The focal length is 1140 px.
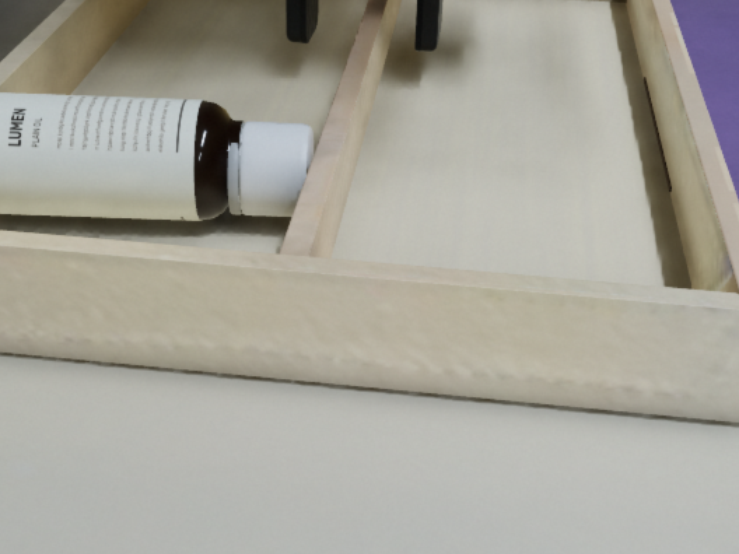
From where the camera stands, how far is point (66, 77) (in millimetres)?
329

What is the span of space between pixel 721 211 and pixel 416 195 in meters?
0.079

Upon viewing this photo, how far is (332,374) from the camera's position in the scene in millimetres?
219

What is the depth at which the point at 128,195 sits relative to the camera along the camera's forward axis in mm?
251

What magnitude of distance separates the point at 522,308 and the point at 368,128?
125mm

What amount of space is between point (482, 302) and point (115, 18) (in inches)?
8.42

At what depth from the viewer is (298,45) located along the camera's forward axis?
1.232 feet

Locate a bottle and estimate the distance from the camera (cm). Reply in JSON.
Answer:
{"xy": [188, 162], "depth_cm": 24.8}

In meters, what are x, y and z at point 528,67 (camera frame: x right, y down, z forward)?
(0.051, -0.067, 0.365)

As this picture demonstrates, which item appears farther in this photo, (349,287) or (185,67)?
(185,67)

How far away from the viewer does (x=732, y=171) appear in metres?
0.310

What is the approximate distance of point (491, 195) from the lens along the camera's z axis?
286 millimetres

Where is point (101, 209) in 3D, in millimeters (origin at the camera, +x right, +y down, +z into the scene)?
(-60, -15, 255)

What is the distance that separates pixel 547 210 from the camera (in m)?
0.280

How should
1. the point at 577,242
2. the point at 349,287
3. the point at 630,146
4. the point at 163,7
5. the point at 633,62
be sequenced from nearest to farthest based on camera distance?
the point at 349,287 → the point at 577,242 → the point at 630,146 → the point at 633,62 → the point at 163,7

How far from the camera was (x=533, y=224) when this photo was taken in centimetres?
27.3

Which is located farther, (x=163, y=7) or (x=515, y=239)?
(x=163, y=7)

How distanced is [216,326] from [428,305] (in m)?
0.041
